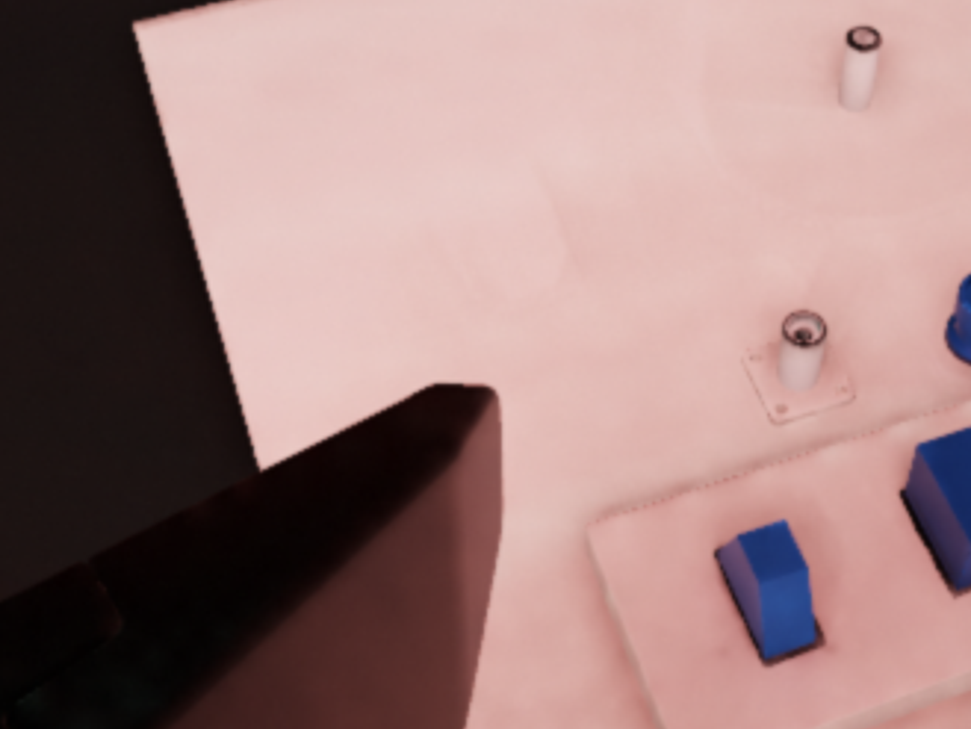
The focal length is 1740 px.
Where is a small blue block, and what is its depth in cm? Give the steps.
Position in the image: (751, 568)
Endpoints: (749, 531), (800, 646)
Size in the image = √((800 - 749)² + (646 - 531)²) = 126 px
Physical size ≈ 2.2 cm
Distance = focal length × physical size / size in the image = 1740 × 2.2 / 126 = 30.4 cm
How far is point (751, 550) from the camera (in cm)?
28.6
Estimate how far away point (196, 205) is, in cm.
35.8
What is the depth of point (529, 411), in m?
0.331
